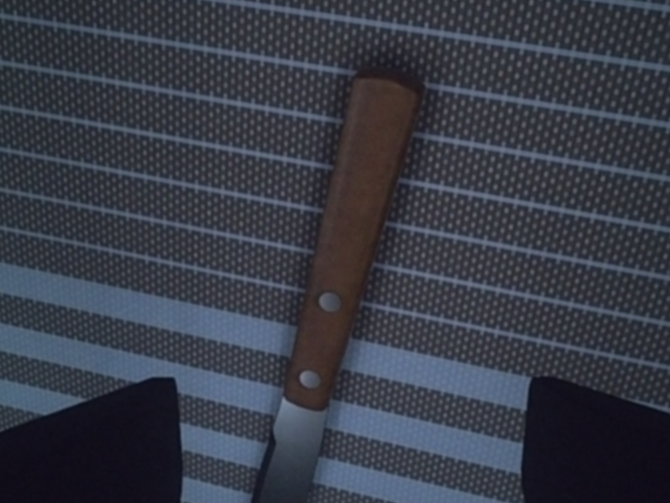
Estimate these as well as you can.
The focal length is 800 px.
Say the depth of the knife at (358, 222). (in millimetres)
about 200 mm
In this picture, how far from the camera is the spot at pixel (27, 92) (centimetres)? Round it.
about 22 cm
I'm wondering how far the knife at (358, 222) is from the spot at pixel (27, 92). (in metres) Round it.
about 0.10 m
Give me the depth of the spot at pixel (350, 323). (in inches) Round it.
about 8 in
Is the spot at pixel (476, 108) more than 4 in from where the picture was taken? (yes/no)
yes
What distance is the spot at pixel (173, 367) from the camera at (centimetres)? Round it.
about 25 cm
